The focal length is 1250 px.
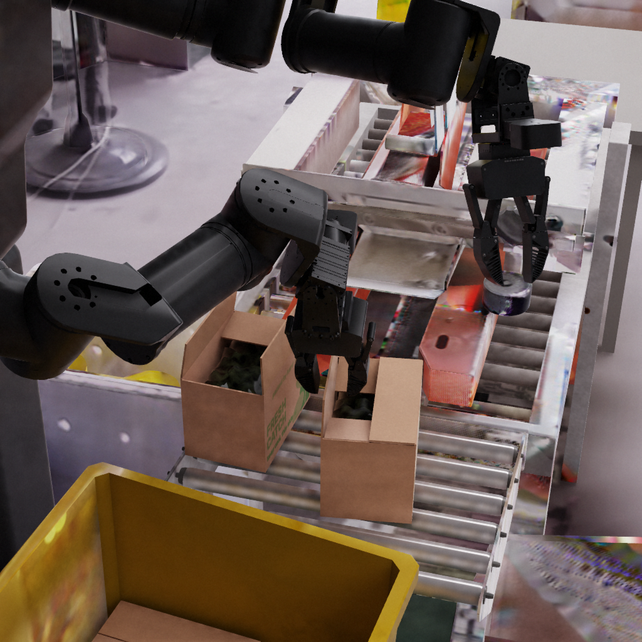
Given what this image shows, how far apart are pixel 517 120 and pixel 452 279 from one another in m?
0.486

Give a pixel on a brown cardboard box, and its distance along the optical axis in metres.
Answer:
(363,489), 1.497 metres

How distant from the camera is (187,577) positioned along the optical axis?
1410 millimetres

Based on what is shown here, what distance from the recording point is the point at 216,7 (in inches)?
61.59

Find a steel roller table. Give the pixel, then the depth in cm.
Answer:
(494, 563), 147.6 cm

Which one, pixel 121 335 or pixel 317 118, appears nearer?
pixel 121 335

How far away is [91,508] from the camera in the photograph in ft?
4.525

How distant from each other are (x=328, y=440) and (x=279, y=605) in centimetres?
20.2

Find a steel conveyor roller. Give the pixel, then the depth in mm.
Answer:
(453,590), 1431 mm

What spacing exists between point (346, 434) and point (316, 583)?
0.664 ft

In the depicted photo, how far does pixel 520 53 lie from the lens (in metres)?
2.903

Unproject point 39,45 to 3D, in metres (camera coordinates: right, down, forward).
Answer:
(-0.322, -0.315, 1.424)

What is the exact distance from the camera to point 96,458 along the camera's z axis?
2290 mm

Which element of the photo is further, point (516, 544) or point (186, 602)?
point (516, 544)

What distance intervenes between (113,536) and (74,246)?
192.2cm

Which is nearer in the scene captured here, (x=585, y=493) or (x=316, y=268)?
(x=316, y=268)

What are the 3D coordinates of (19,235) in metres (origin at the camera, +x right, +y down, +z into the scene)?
(-0.370, -0.105, 1.529)

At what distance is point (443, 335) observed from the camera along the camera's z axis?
1.756 m

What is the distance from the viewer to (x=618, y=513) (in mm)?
2378

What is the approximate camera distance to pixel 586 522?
7.731 feet
